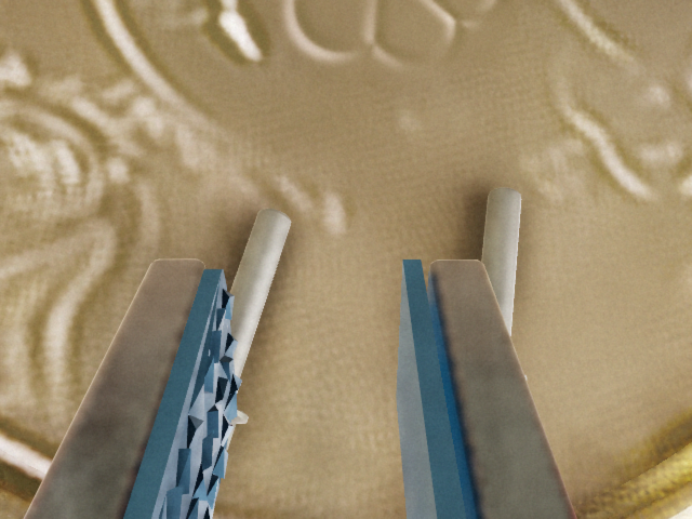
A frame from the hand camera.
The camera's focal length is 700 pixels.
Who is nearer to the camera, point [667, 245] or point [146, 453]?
point [146, 453]
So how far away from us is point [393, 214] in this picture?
5 inches
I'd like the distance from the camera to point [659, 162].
6 inches
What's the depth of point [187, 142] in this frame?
5 inches
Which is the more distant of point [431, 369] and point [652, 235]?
point [652, 235]
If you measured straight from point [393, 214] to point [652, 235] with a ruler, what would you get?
2 inches
